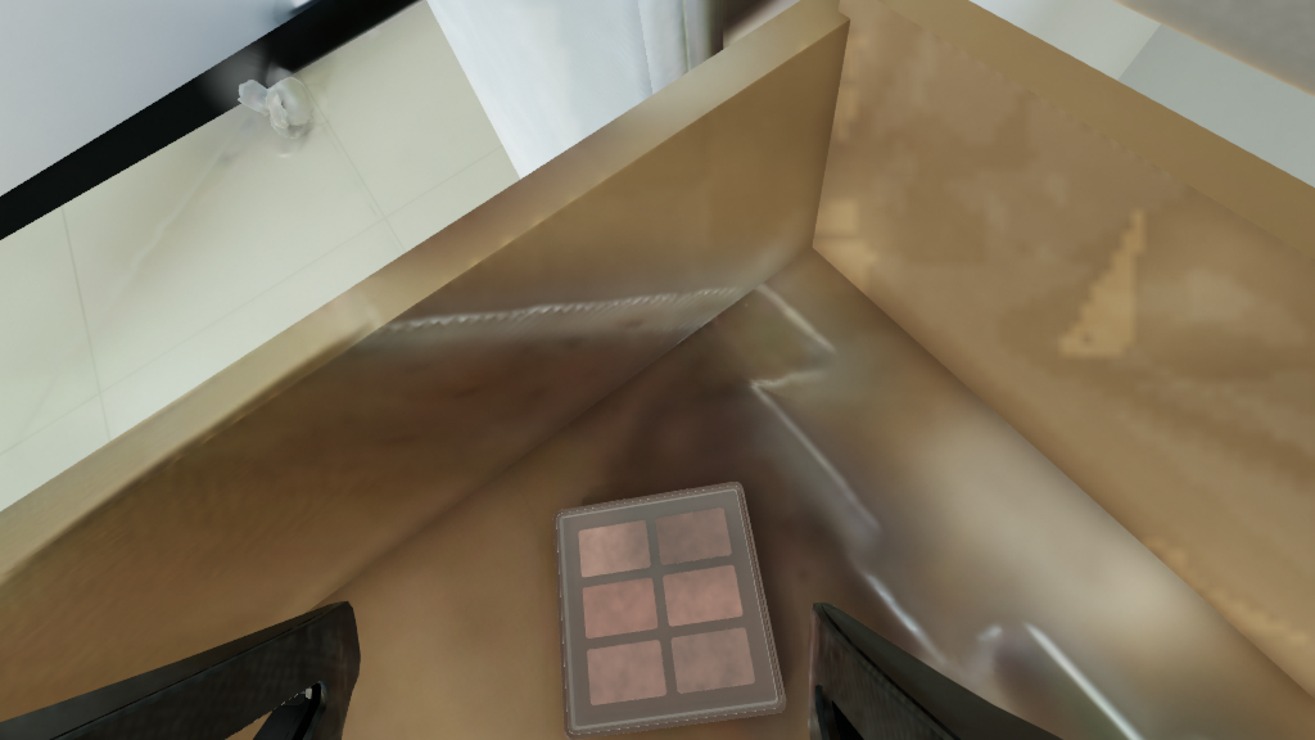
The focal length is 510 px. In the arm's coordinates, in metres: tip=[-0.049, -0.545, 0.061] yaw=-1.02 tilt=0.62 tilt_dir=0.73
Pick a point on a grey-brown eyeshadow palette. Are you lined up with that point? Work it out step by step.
Grey-brown eyeshadow palette: pixel (677, 604)
Where the gripper would land, going straight down: (633, 617)
Error right in the image ≈ 0.012 m
Error up in the image ≈ 0.003 m
Image right, in the arm's axes = (cos(yaw), sin(yaw)) = (cos(-1.02), sin(-1.02)) = (0.523, -0.852)
Image up, in the arm's axes = (-sin(yaw), cos(yaw)) = (0.852, 0.523)
Move = error right × image right + error up × image up = 0.012 × (0.523, -0.852) + 0.003 × (0.852, 0.523) = (0.009, -0.009) m
New position = tip + move = (-0.049, -0.545) + (0.009, -0.009) = (-0.040, -0.554) m
Distance to move = √(0.009² + (-0.009)²) = 0.013 m
Lined up (within 0.02 m)? 0.013 < 0.02, so yes
